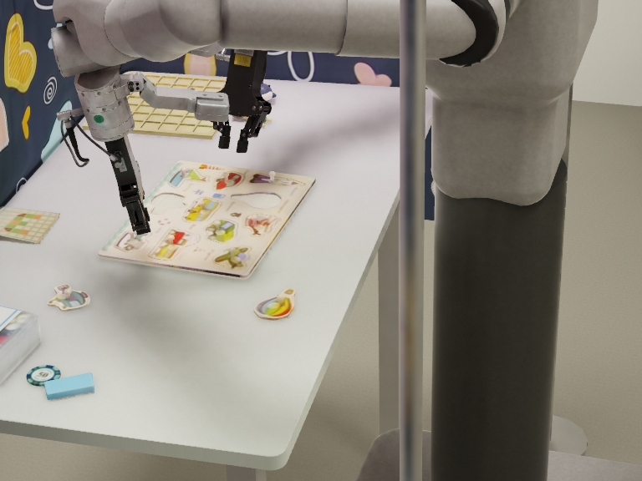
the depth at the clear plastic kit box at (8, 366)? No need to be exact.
1.8 m

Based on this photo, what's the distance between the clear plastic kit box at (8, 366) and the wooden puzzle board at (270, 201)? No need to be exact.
0.5 m

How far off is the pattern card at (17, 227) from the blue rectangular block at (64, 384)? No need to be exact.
0.4 m

